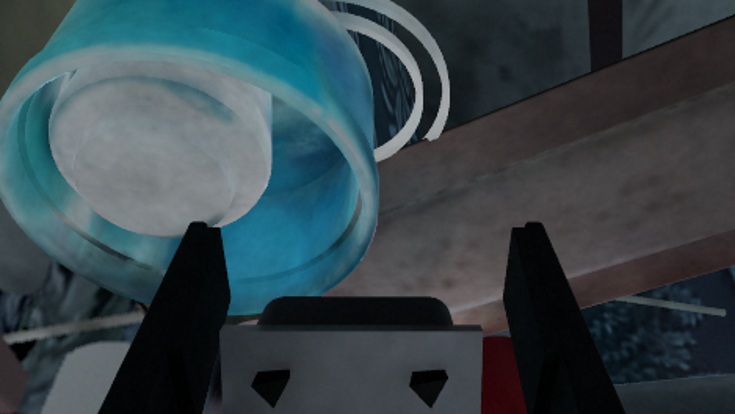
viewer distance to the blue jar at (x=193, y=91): 170 millimeters.
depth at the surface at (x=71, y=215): 206 millimeters.
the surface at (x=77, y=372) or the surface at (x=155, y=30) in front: The surface at (x=155, y=30).
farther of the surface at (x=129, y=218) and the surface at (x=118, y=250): The surface at (x=118, y=250).
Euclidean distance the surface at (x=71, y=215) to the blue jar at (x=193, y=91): 64 millimeters.
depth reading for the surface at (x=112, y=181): 177 millimeters.
